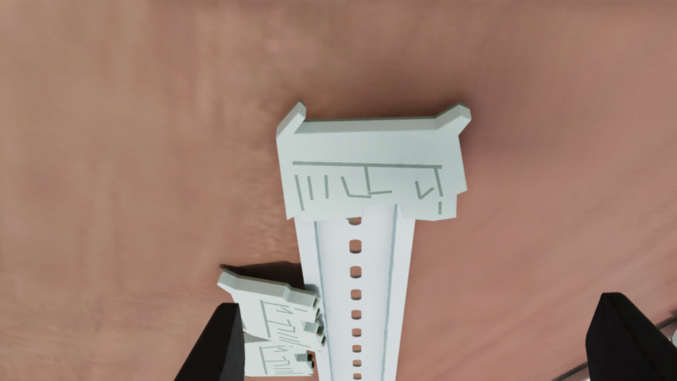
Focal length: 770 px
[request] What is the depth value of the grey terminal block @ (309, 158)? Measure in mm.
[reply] 191 mm from the camera.
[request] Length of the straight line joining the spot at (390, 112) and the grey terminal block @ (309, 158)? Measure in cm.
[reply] Around 2.3 cm.
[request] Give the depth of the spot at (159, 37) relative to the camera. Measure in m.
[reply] Maybe 0.169 m.
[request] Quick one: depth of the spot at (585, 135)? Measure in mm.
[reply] 199 mm from the camera.
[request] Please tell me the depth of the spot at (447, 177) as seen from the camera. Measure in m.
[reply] That's 0.194 m.
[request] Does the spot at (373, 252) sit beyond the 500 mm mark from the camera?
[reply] Nope
